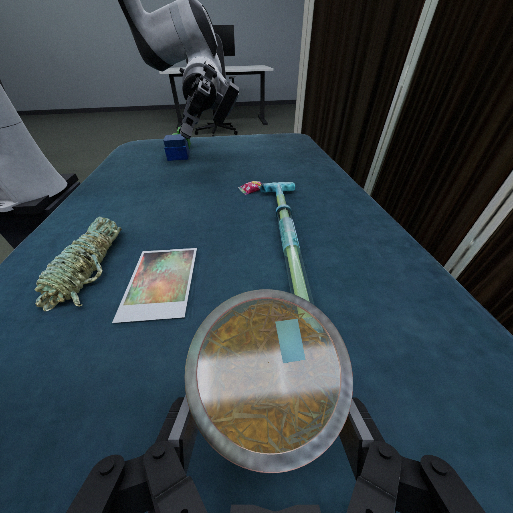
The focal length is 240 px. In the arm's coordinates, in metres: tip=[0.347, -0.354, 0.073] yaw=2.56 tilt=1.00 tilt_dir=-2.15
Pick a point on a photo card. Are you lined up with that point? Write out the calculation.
Photo card: at (155, 287)
Where the gripper would land, going straight down: (266, 398)
Gap right in the picture ≈ -0.152 m
Gap up in the picture ≈ 0.175 m
Picture right, in the arm's axes = (cos(yaw), sin(yaw)) = (cos(2.56), sin(2.56)) = (-0.836, 0.549)
Picture up, in the arm's axes = (-sin(yaw), cos(yaw)) = (-0.549, -0.836)
Move = gap right × picture right + gap up × picture up = -0.152 × (-0.836, 0.549) + 0.175 × (-0.549, -0.836) = (0.031, -0.230) m
New position = tip + move = (0.347, -0.354) + (0.031, -0.230) = (0.378, -0.584) m
Length of the move = √(0.031² + (-0.230)²) = 0.232 m
Lined up (within 0.02 m)? 0.232 ≥ 0.02, so no
